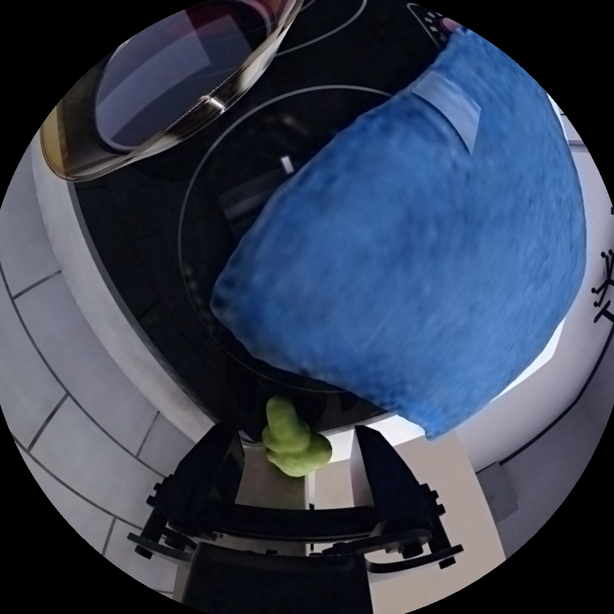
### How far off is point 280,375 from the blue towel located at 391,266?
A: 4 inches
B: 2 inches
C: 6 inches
B

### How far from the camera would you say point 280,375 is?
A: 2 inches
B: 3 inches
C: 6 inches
B

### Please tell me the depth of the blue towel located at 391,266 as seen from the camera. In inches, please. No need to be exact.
2 inches

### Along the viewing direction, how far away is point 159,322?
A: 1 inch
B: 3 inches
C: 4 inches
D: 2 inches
B

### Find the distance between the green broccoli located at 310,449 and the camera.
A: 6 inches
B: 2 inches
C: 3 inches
C

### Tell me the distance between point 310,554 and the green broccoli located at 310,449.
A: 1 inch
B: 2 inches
B

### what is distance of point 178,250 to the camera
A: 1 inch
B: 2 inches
B

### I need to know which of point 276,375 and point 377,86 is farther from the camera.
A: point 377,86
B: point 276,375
B

